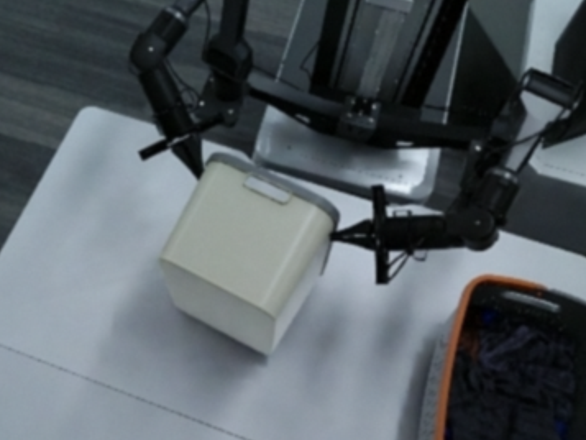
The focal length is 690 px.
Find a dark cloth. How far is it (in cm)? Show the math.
Pixel: (503, 343)
Edge pixels: (521, 382), (556, 330)
Size in pixels = √((556 − 521)² + (382 − 330)²) = 63 px
True size ≈ 11.9 cm
Distance from the camera = focal length × true size ÷ size in pixels = 690 × 11.9 ÷ 63 = 130.3 cm
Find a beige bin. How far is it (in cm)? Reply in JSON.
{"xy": [220, 237], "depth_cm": 112.4}
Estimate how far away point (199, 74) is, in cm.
262.4
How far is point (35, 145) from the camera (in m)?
2.48
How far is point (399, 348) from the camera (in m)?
1.38
